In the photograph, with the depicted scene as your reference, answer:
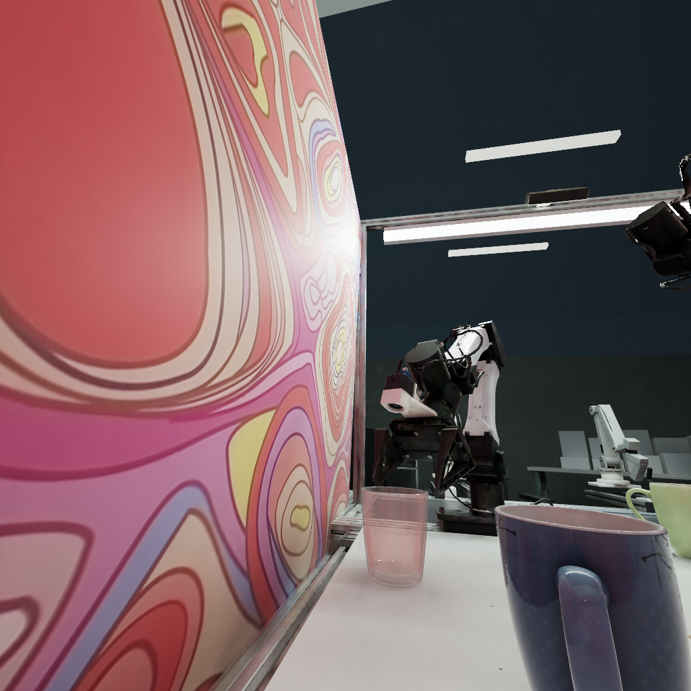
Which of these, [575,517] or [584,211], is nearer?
[575,517]

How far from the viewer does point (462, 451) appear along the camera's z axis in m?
0.42

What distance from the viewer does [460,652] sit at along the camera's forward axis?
0.23m

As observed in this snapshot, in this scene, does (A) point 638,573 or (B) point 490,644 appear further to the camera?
(B) point 490,644

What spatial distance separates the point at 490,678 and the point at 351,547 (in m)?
0.29

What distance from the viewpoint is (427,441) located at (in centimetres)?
46.5

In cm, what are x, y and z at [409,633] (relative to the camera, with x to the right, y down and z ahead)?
(5.0, 22.5, 24.8)

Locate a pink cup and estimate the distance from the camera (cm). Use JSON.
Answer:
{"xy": [391, 540], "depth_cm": 34.5}

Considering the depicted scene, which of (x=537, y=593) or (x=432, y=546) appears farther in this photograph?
(x=432, y=546)

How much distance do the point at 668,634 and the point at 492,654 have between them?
5.37 inches

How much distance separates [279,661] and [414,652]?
0.10m

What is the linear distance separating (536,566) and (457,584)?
243mm

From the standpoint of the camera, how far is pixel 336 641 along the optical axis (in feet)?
0.77

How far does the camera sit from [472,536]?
1.855ft

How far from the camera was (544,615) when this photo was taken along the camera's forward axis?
6.02 inches

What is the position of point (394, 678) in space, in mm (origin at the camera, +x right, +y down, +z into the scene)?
(31, 208, 198)

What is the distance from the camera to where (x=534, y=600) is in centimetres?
15.8

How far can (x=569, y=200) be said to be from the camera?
0.96 meters
